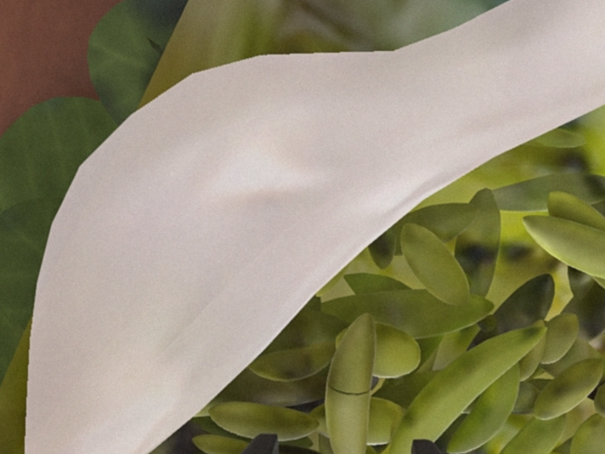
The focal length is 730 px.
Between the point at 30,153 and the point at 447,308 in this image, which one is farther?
the point at 30,153

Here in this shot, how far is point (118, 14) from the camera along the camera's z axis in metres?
0.161

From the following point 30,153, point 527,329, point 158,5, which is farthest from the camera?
point 30,153

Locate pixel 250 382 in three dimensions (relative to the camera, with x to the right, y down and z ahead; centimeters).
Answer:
(-1.0, 3.0, 14.4)

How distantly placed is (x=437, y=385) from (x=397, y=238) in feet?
0.099

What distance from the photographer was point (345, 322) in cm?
14.4

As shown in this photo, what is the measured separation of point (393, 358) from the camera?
13.8cm

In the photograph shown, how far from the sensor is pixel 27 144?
19.6 centimetres

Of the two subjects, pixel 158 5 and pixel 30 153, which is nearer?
pixel 158 5

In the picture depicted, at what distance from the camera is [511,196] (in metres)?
0.145

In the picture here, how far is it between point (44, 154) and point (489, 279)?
11.8cm

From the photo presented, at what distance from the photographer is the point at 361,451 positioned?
136 millimetres

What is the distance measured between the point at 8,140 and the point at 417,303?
0.383 feet

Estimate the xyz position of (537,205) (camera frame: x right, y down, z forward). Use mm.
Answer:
(47, -4, 145)

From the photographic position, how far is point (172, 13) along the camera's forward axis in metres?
0.158

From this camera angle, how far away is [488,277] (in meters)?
0.153

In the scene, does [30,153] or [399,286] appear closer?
[399,286]

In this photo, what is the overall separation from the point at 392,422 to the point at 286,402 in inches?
0.88

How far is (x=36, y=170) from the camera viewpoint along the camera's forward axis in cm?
19.7

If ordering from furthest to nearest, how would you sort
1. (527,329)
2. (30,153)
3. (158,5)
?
(30,153)
(158,5)
(527,329)

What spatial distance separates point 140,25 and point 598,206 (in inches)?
4.06

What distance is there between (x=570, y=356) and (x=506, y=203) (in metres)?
0.038

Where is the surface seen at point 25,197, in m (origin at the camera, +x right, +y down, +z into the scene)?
(-0.073, -0.008, 0.198)
